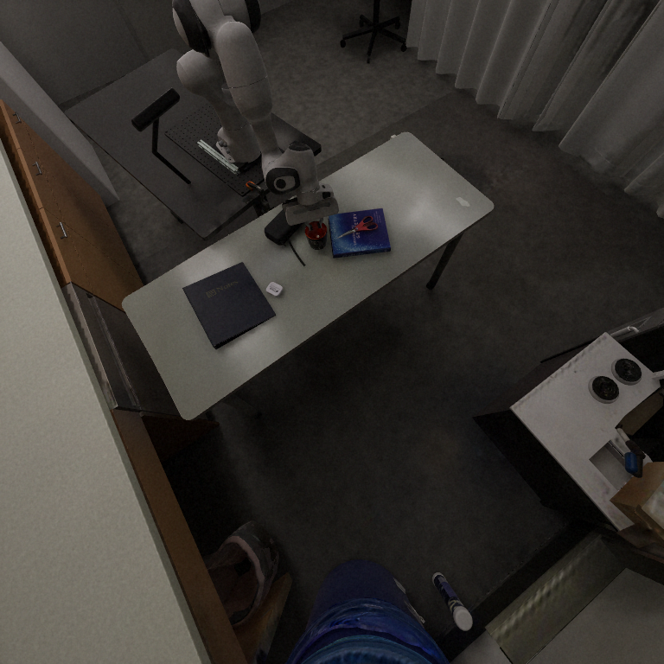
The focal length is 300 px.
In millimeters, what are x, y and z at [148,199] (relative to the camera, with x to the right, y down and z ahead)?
(-1473, -1064, 2387)

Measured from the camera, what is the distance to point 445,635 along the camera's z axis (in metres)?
1.344

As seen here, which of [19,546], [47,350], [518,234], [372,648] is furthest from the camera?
[518,234]

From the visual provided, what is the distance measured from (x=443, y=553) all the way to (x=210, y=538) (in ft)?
3.882

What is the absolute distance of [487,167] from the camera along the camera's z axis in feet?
7.514

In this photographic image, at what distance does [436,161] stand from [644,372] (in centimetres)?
127.9

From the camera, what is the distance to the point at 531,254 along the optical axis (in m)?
2.008

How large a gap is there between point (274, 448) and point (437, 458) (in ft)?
2.961

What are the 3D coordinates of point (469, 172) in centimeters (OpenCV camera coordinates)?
(105.8, -122.3, 228.3)

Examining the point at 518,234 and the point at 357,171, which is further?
the point at 518,234

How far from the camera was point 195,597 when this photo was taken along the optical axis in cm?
81.7

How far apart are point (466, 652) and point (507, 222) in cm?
236.5

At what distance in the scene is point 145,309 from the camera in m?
1.199

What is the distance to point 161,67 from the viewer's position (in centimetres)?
165.1

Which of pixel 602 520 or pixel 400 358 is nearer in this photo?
pixel 602 520

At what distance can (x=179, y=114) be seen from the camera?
4.953 ft

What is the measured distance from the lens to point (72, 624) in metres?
0.750
